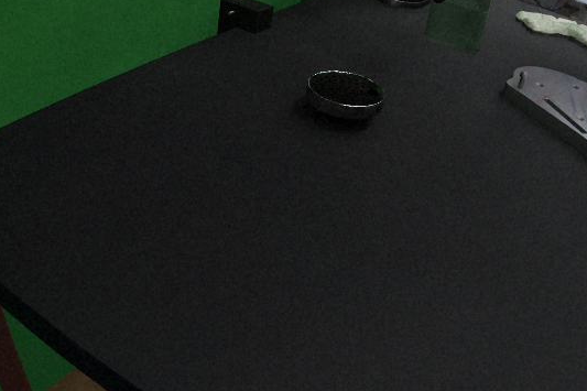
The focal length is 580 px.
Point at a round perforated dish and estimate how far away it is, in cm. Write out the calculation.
Location: (356, 115)
Endpoints: (306, 91), (381, 106)
Apparent size = sqrt((381 - 306)^2 + (106 - 91)^2) = 76 px
Real size ≈ 8.4 cm
Depth = focal length * real size / apparent size = 580 * 8.4 / 76 = 64.1 cm
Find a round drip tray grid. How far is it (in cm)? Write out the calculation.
Location: (335, 83)
Endpoints: (310, 82), (383, 97)
Apparent size = sqrt((383 - 310)^2 + (97 - 82)^2) = 75 px
Real size ≈ 8.4 cm
Depth = focal length * real size / apparent size = 580 * 8.4 / 75 = 65.0 cm
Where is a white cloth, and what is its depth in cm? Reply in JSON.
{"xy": [583, 35], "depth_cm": 115.8}
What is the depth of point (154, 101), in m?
0.617
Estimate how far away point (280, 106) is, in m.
0.665
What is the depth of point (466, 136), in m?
0.686
